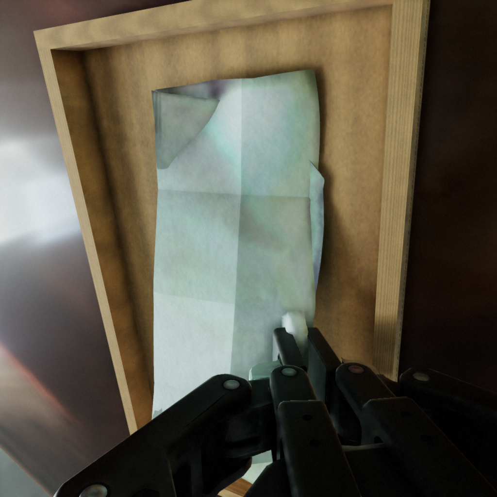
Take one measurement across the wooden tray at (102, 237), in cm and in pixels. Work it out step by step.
Real size ≈ 1.9 cm
Edge pixels: (84, 242), (117, 234)
Size in pixels = √((117 - 84)² + (242 - 234)²) = 34 px
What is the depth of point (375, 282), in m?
0.166
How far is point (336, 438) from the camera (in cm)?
8.6
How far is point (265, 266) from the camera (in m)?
0.165
